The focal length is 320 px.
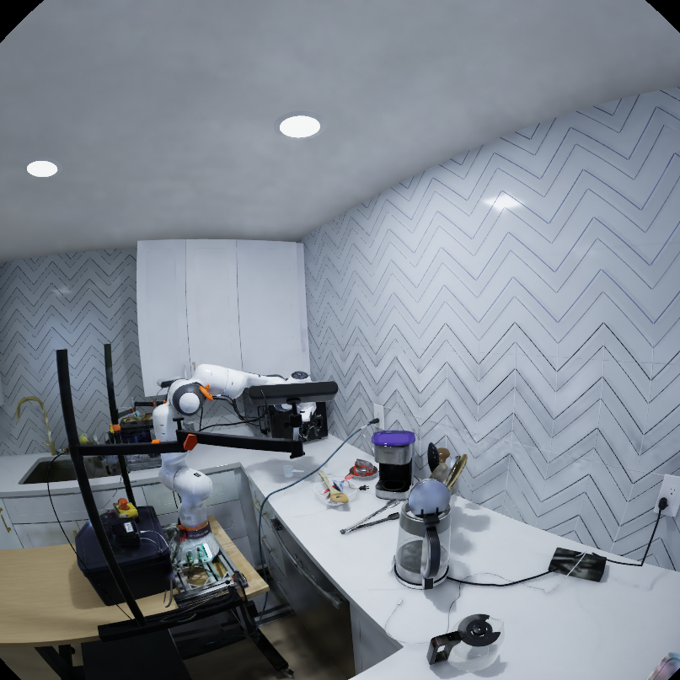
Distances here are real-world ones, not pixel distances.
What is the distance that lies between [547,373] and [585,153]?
0.676 meters

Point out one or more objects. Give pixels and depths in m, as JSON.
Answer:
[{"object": "glass container", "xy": [429, 505], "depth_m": 0.677}, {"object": "glass carafe", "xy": [460, 648], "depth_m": 0.380}]

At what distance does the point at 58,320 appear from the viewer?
1530 mm

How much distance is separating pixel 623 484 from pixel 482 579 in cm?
48.6

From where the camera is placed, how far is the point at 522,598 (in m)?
0.530

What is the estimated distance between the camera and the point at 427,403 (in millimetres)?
1268

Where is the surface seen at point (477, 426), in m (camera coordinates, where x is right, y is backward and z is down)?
(0.499, -1.053, 0.313)

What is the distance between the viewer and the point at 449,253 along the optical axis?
1.112m

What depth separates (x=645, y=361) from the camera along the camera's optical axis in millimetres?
547

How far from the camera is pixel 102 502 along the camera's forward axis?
3.903 feet

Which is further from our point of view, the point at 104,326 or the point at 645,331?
the point at 104,326

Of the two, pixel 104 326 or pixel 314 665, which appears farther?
pixel 104 326

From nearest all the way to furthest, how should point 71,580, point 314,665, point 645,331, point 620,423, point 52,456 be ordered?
1. point 645,331
2. point 620,423
3. point 71,580
4. point 314,665
5. point 52,456

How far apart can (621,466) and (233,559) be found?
139.8 cm

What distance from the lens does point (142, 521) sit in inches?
36.51

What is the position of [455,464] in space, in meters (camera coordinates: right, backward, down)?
(0.368, -0.915, 0.396)

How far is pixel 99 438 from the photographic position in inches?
66.00

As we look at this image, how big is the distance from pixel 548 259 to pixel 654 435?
59.0cm
